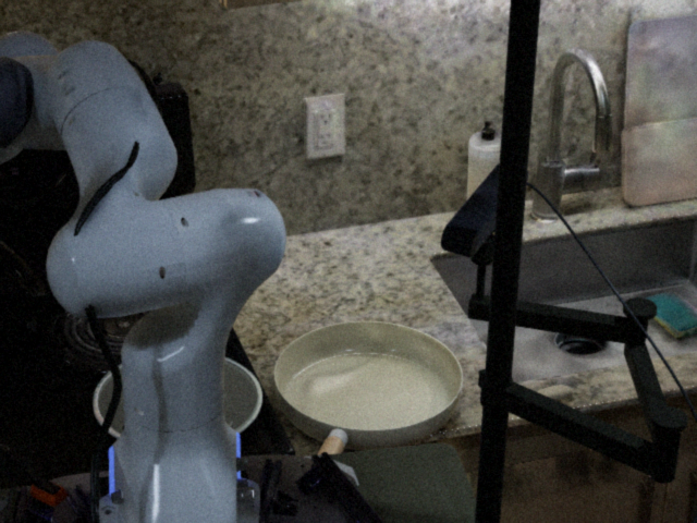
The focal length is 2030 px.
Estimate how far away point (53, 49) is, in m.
2.431
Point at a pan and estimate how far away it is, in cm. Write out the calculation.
Location: (389, 369)
Edge pixels: (276, 394), (462, 375)
Size in the image = sqrt((462 - 276)**2 + (394 - 375)**2) = 187 px
Physical size ~ 28.6 cm
Distance from the camera = focal length * physical size / size in the image = 2030 * 28.6 / 187 = 310.5 cm
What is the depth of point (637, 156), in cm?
358.6
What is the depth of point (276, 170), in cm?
344.0
